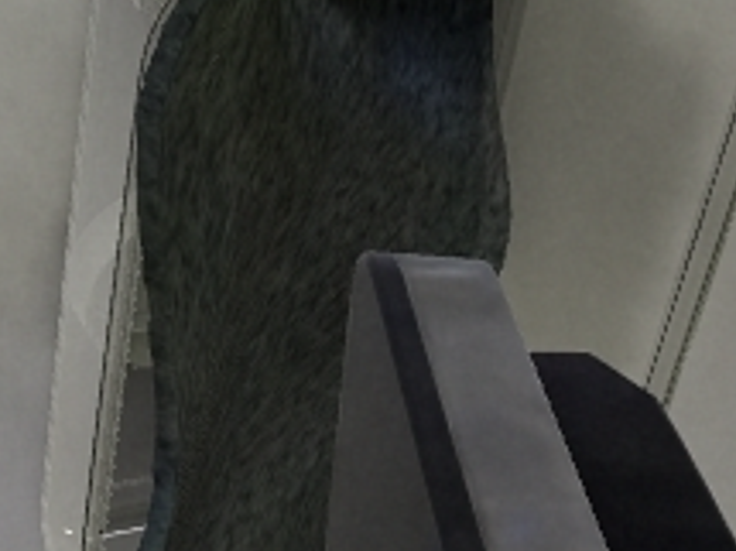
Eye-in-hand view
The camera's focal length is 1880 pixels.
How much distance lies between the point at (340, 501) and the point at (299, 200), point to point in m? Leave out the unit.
0.192
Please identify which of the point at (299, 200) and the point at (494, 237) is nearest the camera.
point at (299, 200)
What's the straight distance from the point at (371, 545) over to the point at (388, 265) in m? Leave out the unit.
0.013
